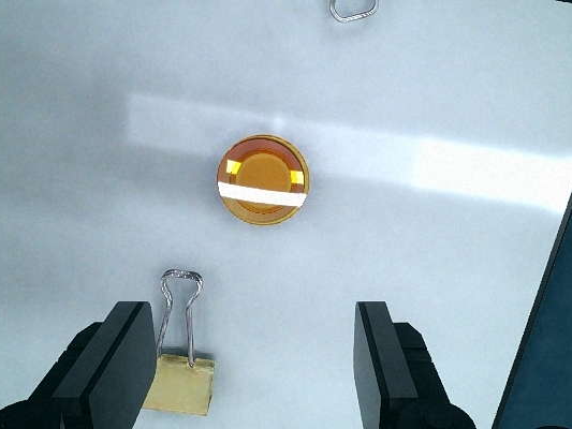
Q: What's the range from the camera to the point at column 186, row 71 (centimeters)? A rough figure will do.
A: Somewhere near 17 cm.
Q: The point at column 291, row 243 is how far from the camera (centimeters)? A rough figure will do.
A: 19 cm from the camera.
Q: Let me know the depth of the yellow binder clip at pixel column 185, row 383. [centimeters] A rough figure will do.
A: 20 cm, roughly.
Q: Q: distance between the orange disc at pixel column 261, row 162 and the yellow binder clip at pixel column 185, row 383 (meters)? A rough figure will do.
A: approx 0.09 m
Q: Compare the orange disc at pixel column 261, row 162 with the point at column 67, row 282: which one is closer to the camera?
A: That's the orange disc at pixel column 261, row 162.
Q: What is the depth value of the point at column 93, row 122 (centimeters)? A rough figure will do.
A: The camera is 18 cm from the point at column 93, row 122.
